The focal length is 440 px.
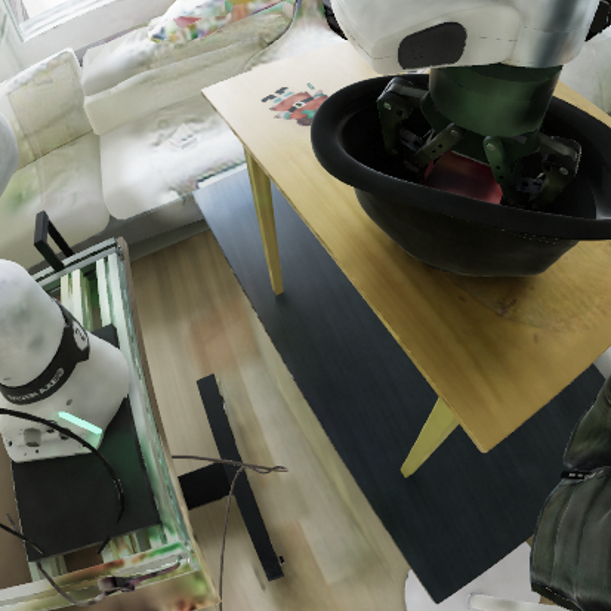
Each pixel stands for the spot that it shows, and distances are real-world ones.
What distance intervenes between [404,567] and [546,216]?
3.583ft

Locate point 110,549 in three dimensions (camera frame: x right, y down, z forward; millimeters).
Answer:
(-241, 284, 432)

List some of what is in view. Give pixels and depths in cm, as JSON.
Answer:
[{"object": "patterned pillow", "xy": [228, 8], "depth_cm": 132.0}]

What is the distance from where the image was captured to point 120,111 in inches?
56.84

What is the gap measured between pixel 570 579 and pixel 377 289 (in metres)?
0.362

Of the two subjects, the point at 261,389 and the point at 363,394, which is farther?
the point at 261,389

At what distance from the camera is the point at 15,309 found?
1.126 ft

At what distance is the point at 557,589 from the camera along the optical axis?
0.349m

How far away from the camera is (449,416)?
43.5cm

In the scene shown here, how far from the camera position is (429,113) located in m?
0.263

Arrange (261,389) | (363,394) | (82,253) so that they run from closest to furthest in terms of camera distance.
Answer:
(82,253), (363,394), (261,389)

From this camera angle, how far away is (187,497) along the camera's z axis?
109.9 cm

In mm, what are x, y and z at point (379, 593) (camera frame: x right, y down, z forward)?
(182, 769, 980)

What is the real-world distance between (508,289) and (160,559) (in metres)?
0.478

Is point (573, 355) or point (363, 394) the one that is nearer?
point (573, 355)

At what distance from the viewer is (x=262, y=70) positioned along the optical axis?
60.4 centimetres

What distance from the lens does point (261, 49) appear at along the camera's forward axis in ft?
4.796

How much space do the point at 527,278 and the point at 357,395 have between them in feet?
1.812
